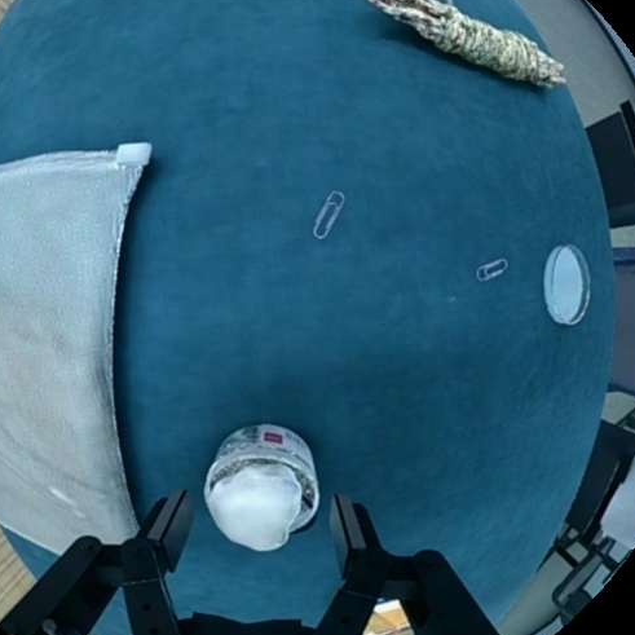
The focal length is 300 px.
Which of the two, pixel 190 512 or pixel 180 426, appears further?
pixel 180 426

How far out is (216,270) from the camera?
0.484ft

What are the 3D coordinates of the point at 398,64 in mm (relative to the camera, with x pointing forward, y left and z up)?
(148, -64, 173)

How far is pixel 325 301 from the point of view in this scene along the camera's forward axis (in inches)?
6.16

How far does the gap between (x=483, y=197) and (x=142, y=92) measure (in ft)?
0.769

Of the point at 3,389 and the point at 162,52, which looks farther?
the point at 162,52

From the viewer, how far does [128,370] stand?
14.6 cm

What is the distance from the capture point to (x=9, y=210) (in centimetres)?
9.5

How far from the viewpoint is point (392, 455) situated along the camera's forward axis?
0.563 ft

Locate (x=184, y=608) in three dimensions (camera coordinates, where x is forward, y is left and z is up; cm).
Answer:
(17.1, 11.7, -29.4)

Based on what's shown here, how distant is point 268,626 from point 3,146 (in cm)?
33.9

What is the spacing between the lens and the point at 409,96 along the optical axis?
0.495 ft

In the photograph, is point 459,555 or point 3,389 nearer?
point 3,389

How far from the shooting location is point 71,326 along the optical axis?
0.382ft

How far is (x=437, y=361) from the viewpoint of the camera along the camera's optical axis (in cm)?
16.9

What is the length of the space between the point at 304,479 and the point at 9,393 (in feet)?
0.599

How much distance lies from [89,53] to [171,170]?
0.159 m
